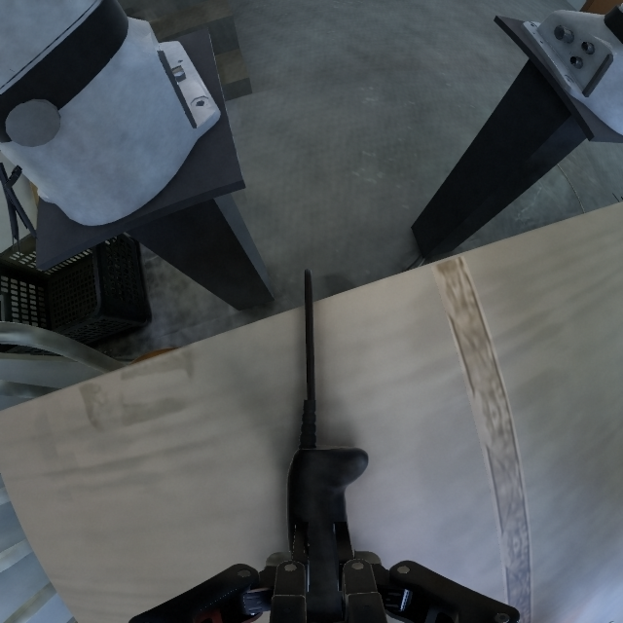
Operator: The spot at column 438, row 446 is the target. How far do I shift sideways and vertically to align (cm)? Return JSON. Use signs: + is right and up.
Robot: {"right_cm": 8.2, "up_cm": 3.4}
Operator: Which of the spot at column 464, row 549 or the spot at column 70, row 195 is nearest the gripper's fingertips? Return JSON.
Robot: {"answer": "spot at column 464, row 549"}
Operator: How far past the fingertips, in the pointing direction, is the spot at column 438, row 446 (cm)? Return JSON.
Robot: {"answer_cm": 4.6}
